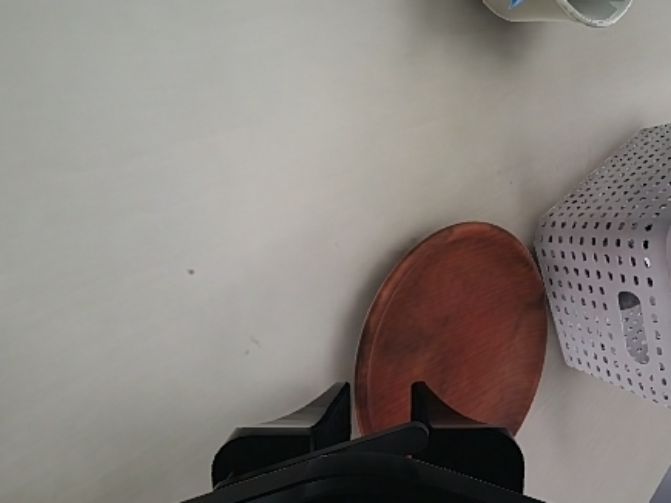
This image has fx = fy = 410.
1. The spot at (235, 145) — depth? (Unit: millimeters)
About 167 millimeters.
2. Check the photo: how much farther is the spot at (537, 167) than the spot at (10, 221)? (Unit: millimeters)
Looks like 126 millimeters.
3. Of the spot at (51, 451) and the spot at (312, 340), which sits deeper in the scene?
It would be the spot at (312, 340).
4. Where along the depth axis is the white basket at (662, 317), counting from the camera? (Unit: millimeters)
About 206 millimeters.
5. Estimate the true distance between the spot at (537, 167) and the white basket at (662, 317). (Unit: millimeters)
Estimated: 120 millimeters.
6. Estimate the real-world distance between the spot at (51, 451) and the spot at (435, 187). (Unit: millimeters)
That's roughly 190 millimeters.
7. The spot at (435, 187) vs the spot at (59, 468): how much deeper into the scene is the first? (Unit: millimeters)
72 millimeters farther.
